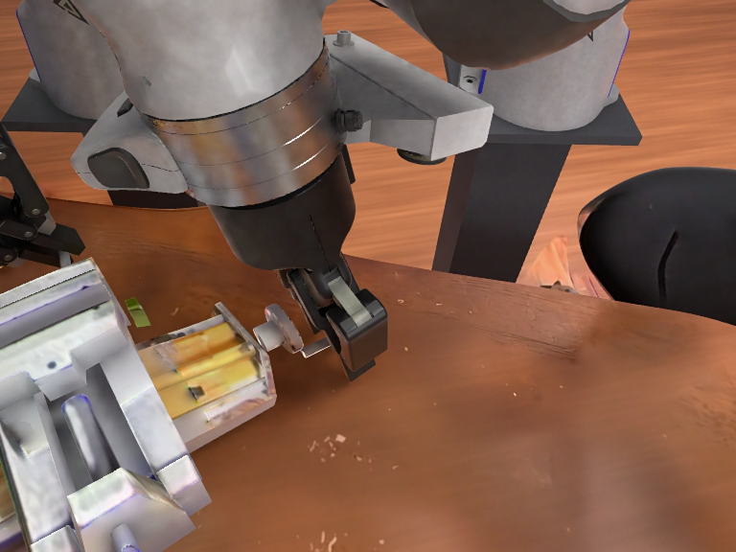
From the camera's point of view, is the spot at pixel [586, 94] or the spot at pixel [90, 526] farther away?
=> the spot at pixel [586, 94]
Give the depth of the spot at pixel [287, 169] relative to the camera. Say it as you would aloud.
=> two hundred thirty-seven millimetres
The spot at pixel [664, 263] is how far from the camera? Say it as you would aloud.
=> eight hundred thirty millimetres
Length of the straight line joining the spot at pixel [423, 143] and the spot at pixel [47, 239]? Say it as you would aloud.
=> two hundred seventy-two millimetres
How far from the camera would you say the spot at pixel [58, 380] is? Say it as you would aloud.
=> two hundred eighty-three millimetres
